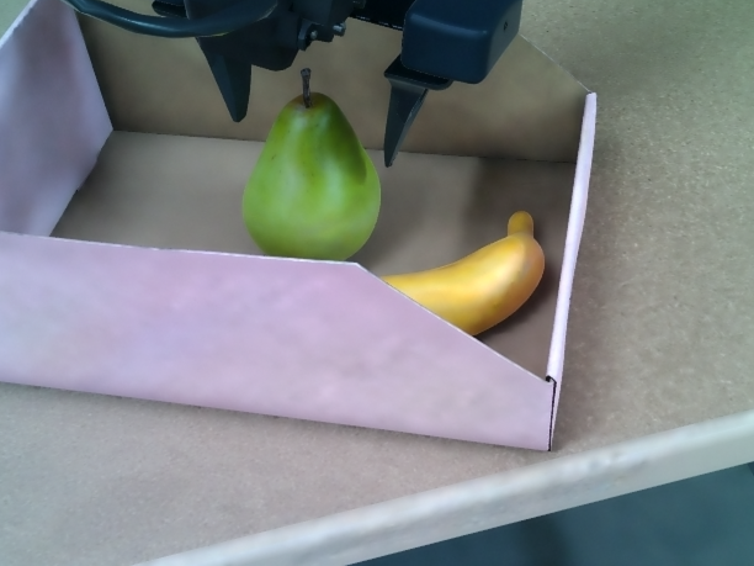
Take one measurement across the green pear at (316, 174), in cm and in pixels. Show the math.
Real size ~ 6.8 cm
Endpoints: (262, 150), (380, 203)
Apparent size = sqrt((380 - 262)**2 + (203 - 150)**2) = 129 px
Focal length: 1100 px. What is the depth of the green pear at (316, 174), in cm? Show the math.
Distance from the camera = focal length * real size / apparent size = 1100 * 6.8 / 129 = 58.0 cm
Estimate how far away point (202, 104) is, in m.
0.671
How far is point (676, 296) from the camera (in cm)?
56.5
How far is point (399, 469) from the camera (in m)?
0.507
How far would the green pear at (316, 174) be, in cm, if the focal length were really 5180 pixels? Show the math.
Distance from the camera = focal length * real size / apparent size = 5180 * 6.8 / 129 = 273.1 cm
